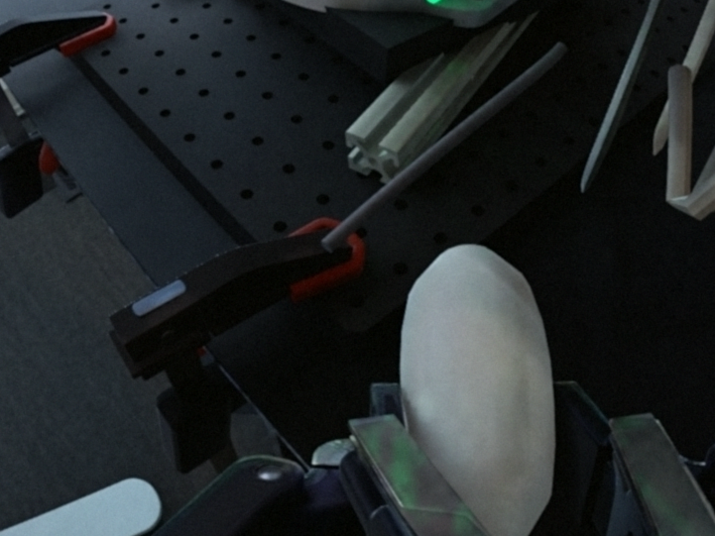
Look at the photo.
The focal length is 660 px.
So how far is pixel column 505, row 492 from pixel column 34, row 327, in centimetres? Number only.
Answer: 113.7
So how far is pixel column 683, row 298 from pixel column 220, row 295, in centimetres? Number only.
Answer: 21.1
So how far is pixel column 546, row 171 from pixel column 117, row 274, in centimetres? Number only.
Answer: 100.6
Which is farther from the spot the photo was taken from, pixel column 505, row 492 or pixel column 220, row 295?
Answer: pixel column 220, row 295
